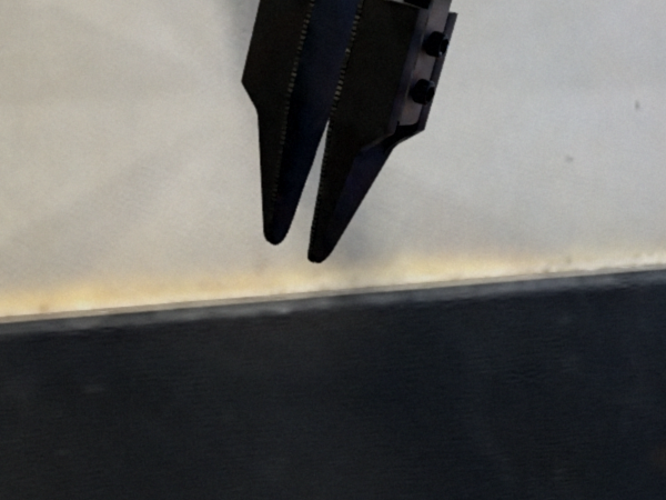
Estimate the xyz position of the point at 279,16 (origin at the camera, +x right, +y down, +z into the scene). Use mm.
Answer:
(-11, -49, 249)

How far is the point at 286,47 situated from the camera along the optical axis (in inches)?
9.79

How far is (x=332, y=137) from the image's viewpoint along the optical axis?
0.247 meters

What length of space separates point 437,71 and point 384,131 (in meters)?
0.022

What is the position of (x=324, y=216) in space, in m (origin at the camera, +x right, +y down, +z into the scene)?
(-0.002, -0.007, 0.255)

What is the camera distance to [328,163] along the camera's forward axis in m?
0.250

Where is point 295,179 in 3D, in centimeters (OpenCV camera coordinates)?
(-0.8, -1.6, 26.5)

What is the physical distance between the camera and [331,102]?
0.266m

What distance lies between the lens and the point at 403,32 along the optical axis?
0.236 m

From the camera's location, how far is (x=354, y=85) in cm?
24.2

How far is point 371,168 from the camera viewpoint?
0.257 metres

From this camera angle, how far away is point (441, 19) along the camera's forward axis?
0.244 meters

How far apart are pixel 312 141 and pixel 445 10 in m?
0.043

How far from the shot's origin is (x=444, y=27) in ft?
0.812
